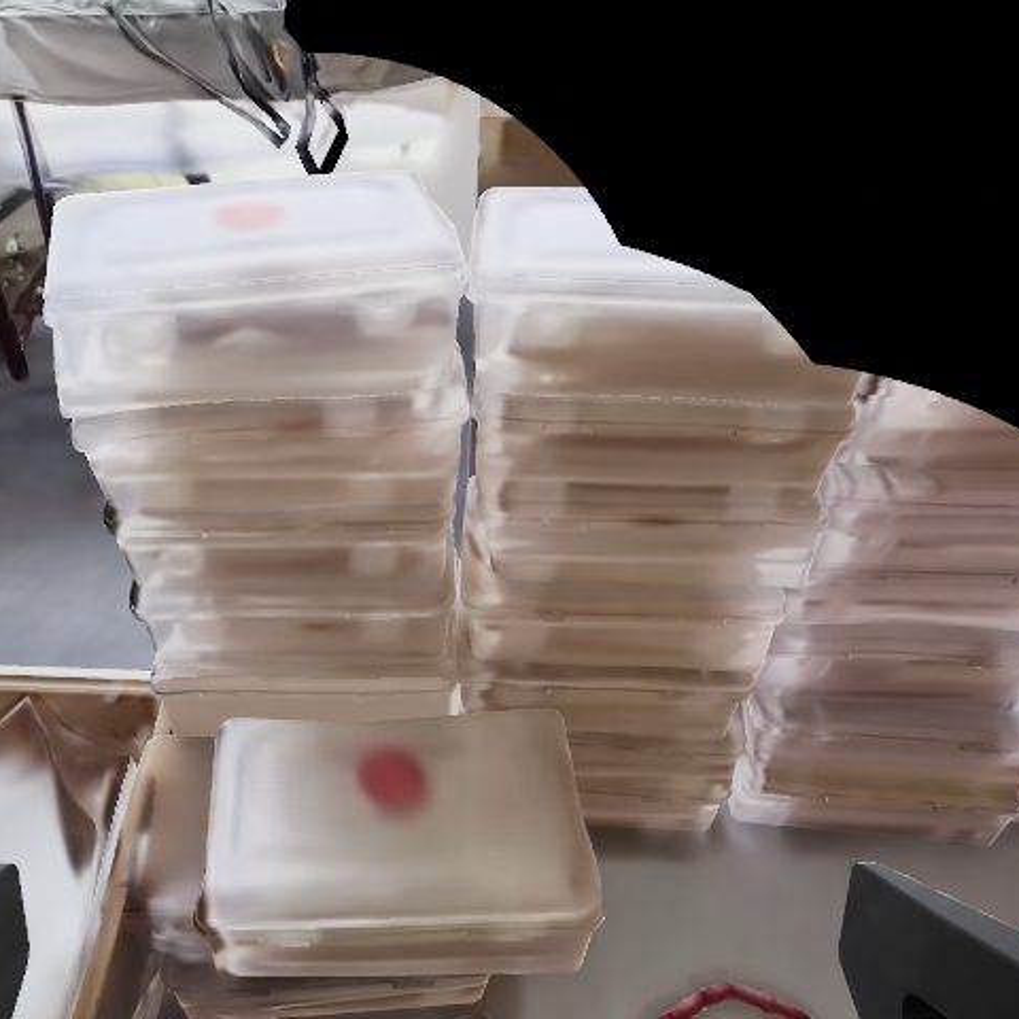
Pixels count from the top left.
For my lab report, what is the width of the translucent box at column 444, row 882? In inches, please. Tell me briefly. Measured across, the translucent box at column 444, row 882 comes to 2.8 inches.
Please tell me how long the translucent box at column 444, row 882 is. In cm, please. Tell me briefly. The longest visible dimension of the translucent box at column 444, row 882 is 10.6 centimetres.
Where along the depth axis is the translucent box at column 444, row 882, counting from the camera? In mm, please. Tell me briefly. Along the camera's viewing axis, the translucent box at column 444, row 882 is 266 millimetres out.
